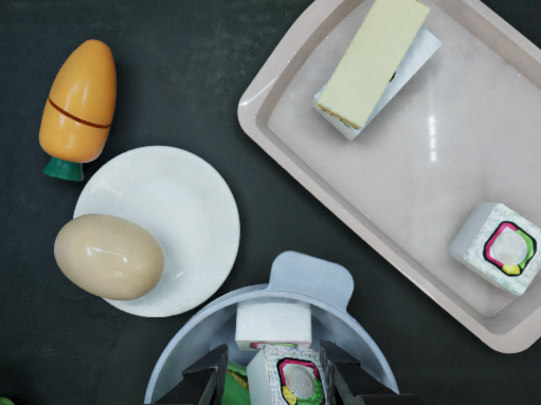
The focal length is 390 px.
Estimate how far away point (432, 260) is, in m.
0.235
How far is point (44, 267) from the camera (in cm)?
24.2
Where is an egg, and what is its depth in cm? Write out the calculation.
Location: (123, 254)
Edge pixels: (56, 238), (163, 274)
Apparent size = √((163 - 56)² + (274 - 238)²) = 113 px
Actual size ≈ 5.7 cm
Depth = focal length × actual size / apparent size = 390 × 5.7 / 113 = 19.7 cm
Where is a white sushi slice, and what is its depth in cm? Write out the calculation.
Location: (508, 241)
Edge pixels: (481, 276), (521, 216)
Apparent size = √((521 - 481)² + (276 - 216)²) = 72 px
Actual size ≈ 4.0 cm
Depth = focal length × actual size / apparent size = 390 × 4.0 / 72 = 21.7 cm
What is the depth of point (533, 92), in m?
0.239
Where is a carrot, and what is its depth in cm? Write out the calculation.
Location: (82, 107)
Edge pixels: (62, 178), (96, 40)
Apparent size = √((96 - 62)² + (178 - 40)²) = 142 px
Actual size ≈ 8.0 cm
Depth = focal length × actual size / apparent size = 390 × 8.0 / 142 = 22.0 cm
